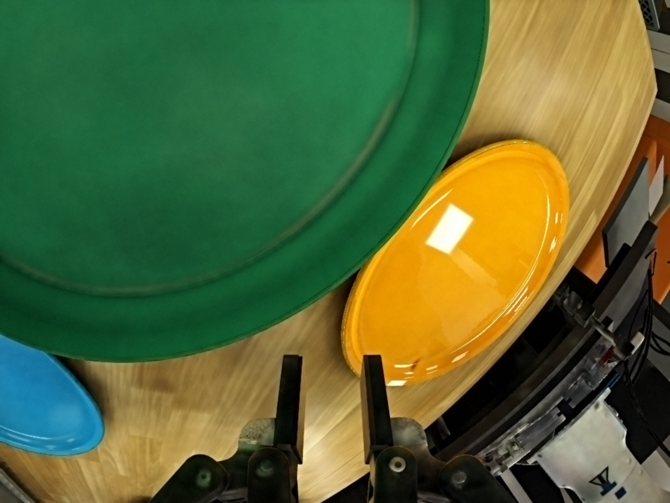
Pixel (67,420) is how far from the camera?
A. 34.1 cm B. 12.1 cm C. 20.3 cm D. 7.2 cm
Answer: B.
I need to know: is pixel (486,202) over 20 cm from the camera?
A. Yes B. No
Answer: B.
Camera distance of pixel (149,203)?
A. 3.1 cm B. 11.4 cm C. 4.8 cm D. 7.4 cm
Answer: D.
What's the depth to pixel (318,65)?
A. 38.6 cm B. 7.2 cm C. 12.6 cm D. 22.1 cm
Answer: B.
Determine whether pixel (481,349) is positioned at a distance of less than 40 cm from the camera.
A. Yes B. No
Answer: A.
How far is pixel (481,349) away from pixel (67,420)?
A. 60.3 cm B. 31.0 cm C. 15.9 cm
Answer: B.
